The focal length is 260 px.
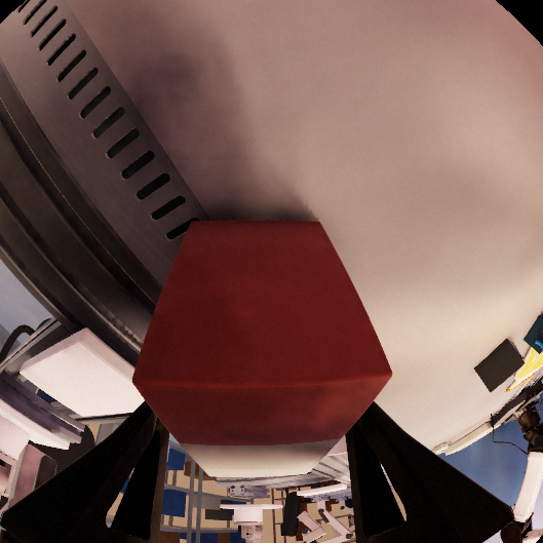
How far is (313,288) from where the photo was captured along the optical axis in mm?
66

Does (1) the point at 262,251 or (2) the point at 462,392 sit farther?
(2) the point at 462,392

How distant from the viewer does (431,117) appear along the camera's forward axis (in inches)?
3.04

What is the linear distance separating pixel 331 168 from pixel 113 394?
0.589 ft

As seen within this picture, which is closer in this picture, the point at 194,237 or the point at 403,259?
the point at 194,237

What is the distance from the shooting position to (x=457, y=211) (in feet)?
0.33

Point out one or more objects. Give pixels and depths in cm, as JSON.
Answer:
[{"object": "binder clip", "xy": [536, 335], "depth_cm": 16.8}, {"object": "small carton", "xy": [266, 380], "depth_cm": 4.3}]

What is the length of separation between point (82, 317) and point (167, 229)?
0.09 metres

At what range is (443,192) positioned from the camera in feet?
0.32

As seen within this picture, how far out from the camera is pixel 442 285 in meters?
0.13

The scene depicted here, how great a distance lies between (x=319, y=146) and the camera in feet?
0.28

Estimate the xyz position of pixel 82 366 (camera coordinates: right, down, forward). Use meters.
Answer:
(-0.111, 0.054, 0.115)

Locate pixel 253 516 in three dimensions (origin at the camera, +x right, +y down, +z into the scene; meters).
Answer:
(-0.041, 0.643, 0.455)

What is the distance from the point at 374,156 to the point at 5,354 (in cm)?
100.0

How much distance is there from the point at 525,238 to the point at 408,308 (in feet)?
0.34

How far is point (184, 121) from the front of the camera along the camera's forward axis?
7.7cm

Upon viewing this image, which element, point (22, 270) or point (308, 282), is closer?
point (308, 282)

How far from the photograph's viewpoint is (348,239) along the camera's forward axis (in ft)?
0.36
